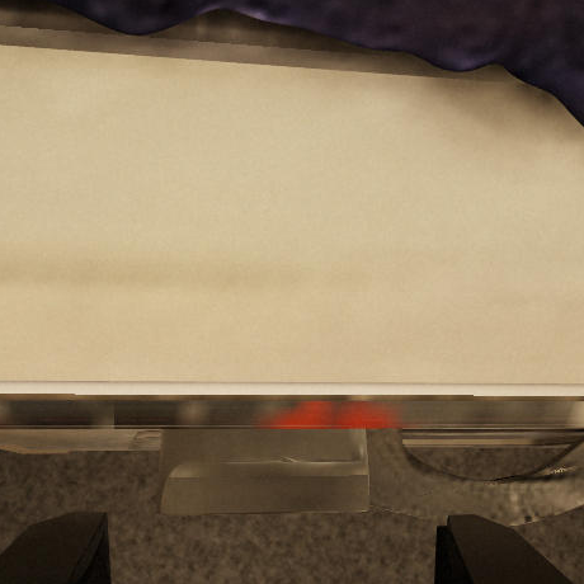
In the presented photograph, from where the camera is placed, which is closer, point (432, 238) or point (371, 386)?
point (371, 386)

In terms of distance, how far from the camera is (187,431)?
16.3 cm

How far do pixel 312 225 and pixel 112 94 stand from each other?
0.030 metres

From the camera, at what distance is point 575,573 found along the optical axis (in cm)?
82.4

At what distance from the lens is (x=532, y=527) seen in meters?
0.824

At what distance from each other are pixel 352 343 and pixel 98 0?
0.165 feet

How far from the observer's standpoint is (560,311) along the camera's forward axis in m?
0.126

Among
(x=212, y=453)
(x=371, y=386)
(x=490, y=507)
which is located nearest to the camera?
(x=371, y=386)

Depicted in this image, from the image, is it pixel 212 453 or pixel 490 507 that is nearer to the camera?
pixel 212 453

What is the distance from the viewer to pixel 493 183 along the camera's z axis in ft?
0.420

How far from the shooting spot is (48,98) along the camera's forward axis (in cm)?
11.9

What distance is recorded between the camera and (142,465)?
0.775 meters

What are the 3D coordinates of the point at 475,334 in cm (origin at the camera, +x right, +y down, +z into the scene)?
(2.4, 0.6, 12.4)

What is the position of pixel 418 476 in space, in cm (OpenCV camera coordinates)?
(3.6, 5.2, 27.0)

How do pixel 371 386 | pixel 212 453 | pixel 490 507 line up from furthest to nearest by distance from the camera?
pixel 490 507
pixel 212 453
pixel 371 386

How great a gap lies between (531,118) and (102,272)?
6.1 centimetres

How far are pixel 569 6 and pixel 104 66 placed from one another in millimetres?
57

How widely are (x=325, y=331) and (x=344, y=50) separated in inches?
1.43

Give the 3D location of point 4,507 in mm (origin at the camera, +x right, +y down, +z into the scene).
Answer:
(-226, 169, 749)

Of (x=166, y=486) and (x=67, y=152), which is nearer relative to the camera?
(x=67, y=152)

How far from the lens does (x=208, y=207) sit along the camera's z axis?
0.120 metres

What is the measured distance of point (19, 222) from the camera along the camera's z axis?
11.6 cm
